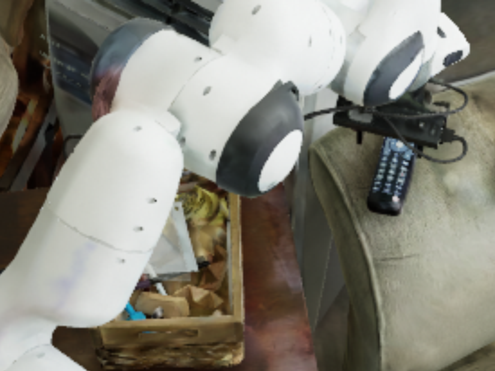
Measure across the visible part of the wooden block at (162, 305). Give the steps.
True size ≈ 7.0 cm
Edges: (136, 301), (188, 309)
Size in pixels = √((188 - 136)² + (309 - 301)²) = 53 px
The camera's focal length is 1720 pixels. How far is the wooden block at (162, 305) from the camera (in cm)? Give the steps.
Distance from the camera = focal length · true size / size in pixels = 1720 · 7.0 / 53 = 227.2 cm
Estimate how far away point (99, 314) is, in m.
1.606
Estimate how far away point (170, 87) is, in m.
1.609
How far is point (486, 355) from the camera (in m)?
2.497
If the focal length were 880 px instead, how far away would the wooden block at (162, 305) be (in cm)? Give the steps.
Distance from the camera = focal length · true size / size in pixels = 880 · 7.0 / 53 = 116.2 cm
